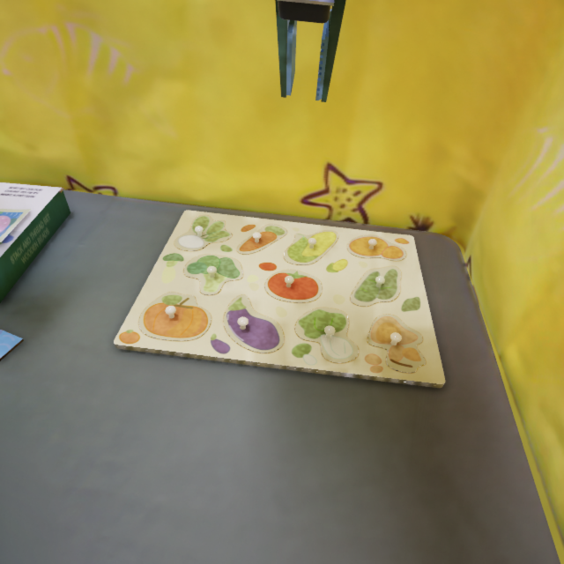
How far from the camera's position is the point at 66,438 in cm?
30.3

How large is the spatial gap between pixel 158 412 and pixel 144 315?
10.3 centimetres

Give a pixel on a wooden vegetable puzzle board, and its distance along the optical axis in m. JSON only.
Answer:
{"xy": [300, 356], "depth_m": 0.362}

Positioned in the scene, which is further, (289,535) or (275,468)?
(275,468)

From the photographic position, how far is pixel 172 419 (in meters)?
0.319

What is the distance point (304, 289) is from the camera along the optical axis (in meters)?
0.426

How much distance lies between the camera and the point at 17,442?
29.8cm

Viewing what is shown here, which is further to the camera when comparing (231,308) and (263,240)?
(263,240)

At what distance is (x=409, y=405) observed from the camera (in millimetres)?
340

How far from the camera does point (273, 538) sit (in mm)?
263

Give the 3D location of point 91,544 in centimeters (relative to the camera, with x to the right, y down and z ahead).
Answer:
(-12.1, 16.6, 25.4)

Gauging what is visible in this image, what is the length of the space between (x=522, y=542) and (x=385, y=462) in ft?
0.319

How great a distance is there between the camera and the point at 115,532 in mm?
260

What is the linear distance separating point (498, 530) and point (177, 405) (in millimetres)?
248

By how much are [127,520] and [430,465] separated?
21.8cm

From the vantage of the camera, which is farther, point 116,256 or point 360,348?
point 116,256

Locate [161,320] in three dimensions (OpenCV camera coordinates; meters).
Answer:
(-0.114, 0.036, 0.383)

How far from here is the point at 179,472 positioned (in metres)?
0.289
